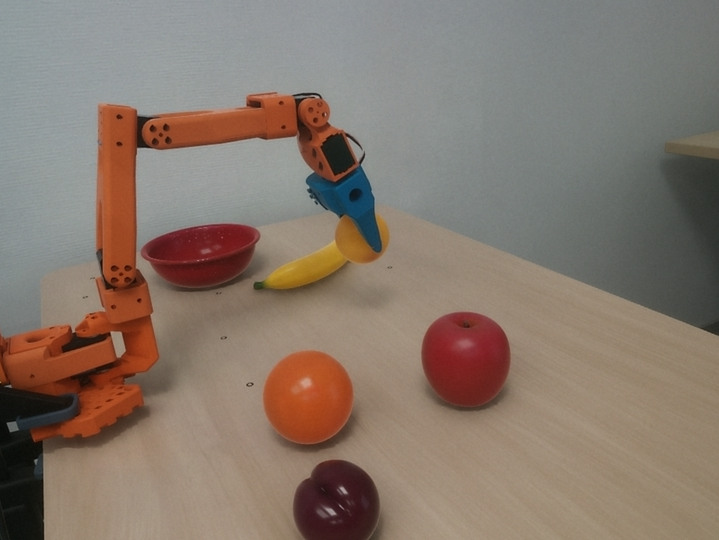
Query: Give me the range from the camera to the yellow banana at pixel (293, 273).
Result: 756mm.
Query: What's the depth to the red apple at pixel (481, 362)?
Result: 462mm or so.
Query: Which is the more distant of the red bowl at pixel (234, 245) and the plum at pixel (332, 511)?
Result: The red bowl is the more distant one.
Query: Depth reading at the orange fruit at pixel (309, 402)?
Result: It's 429mm away.
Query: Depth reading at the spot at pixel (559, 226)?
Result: Looks like 1472mm.
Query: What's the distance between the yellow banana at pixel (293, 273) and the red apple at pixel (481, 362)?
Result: Just about 353mm.
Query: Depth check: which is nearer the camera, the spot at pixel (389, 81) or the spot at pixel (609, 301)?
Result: The spot at pixel (609, 301) is nearer.
